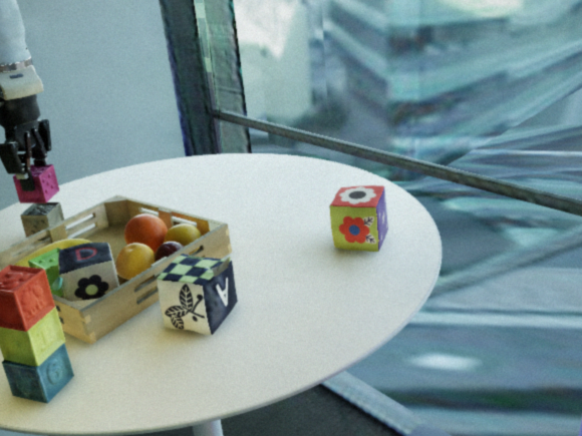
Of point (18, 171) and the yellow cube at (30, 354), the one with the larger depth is point (18, 171).
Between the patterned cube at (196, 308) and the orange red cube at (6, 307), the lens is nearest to the orange red cube.
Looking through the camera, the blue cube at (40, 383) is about 31 inches away.
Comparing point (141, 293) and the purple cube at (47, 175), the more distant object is the purple cube at (47, 175).
